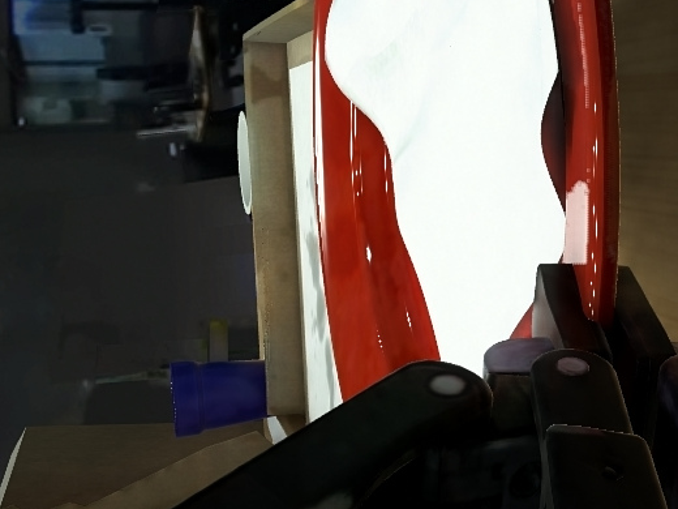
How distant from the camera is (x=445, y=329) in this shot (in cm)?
28.3

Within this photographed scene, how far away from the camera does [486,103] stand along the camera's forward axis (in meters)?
0.235

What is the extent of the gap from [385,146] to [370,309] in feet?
0.211

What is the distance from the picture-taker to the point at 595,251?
0.139 m

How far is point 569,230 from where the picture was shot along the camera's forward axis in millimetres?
167

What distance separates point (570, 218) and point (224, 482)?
0.092m

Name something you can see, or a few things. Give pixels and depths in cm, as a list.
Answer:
- blue plastic cup (198, 394): 103.8 cm

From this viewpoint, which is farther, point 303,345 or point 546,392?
point 303,345

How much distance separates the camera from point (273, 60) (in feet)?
3.238

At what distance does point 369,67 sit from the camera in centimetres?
33.8

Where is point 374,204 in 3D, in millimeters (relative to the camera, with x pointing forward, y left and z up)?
(353, -14, 20)

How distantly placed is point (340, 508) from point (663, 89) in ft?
0.797

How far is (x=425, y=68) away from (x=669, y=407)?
0.611ft

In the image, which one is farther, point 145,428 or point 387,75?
point 145,428

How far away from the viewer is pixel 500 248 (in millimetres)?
233

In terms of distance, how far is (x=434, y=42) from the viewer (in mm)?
273

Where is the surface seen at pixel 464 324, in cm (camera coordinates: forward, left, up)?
(26.6, -3.8, -2.1)

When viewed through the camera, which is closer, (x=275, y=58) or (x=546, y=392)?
(x=546, y=392)
